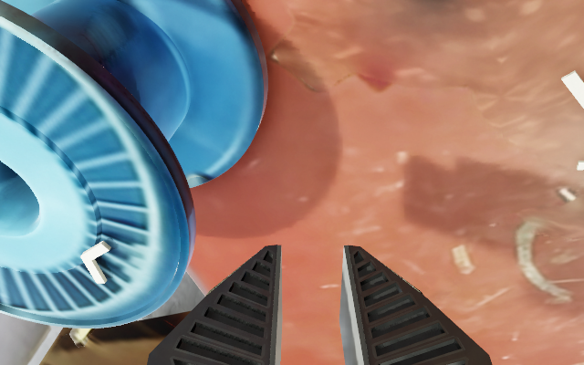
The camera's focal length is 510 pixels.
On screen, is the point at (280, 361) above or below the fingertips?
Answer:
The point at (280, 361) appears below the fingertips in the camera image.
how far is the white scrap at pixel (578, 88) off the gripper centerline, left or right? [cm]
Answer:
Roughly 10.6 cm right for the white scrap at pixel (578, 88).
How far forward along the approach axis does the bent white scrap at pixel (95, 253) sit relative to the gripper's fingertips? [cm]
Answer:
That'd be 2.2 cm.
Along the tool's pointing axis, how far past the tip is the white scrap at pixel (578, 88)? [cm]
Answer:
8.3 cm forward.
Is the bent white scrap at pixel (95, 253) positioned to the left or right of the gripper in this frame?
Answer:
Left, no doubt.
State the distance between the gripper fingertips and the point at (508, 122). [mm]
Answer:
About 127 mm.
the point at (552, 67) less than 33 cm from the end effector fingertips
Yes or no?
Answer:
yes
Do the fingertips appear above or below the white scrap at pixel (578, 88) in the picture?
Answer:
In the picture, the fingertips are below the white scrap at pixel (578, 88).
